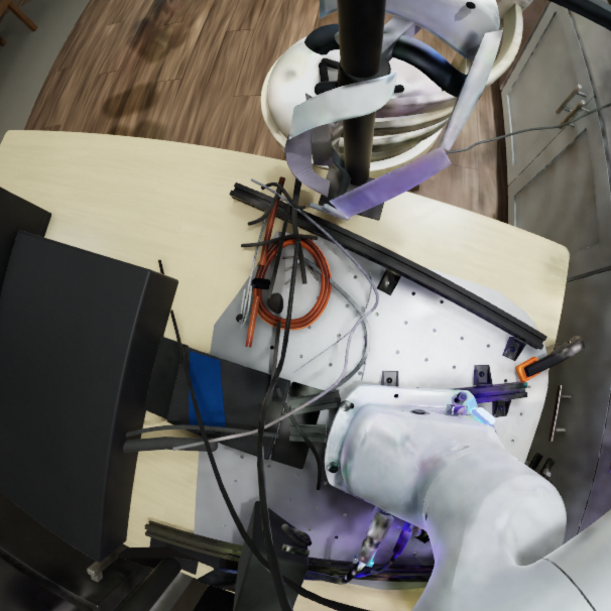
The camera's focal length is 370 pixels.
Q1. Quick check: how far is the spot at pixel (286,478) from the orange cord located at (268,254) (centimetres)? Just the number.
A1. 30.5

Q2. Which sits closer to the camera, the orange cord located at (268,254) or the spot at pixel (521,156), in this frame?
A2. orange cord located at (268,254)

Q3. Find the real distance, not the image one, between the spot at pixel (325,167) and the spot at pixel (136,261). Use centimetres. Just the number.
A3. 43.8

Q4. Which one is more distant from the lens: the spot at pixel (136,261) or the spot at pixel (337,560)?
A4. spot at pixel (136,261)

Q5. How far off is the spot at pixel (325,167) from whoever took this picture (centimetres)? Just the number.
A5. 75.5

Q6. How far is the spot at pixel (510,444) from me, looking through this camera (centimetres)? Just the number.
A6. 43.8

Q7. Could you tell me how far apart the spot at pixel (510,444) and the spot at pixel (337,560) really are (centimetres)? Just the number.
A7. 30.0

